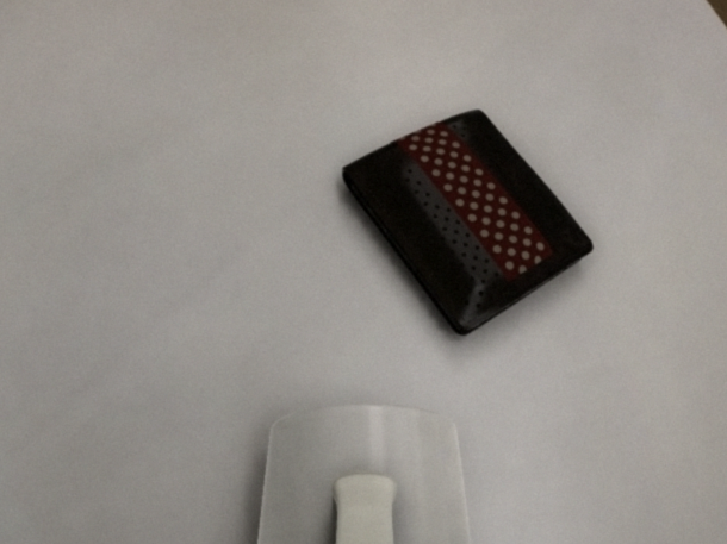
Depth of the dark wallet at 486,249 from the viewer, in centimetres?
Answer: 26.2 cm or so.
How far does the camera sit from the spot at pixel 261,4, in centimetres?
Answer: Roughly 37.8 cm.
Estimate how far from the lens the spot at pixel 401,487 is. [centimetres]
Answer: The camera is 16.0 cm from the spot at pixel 401,487.
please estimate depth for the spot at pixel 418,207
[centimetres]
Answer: It's roughly 27.0 cm from the lens.
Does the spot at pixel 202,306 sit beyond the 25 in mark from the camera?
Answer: No.
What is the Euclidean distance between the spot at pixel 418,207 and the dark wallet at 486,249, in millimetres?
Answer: 39 mm
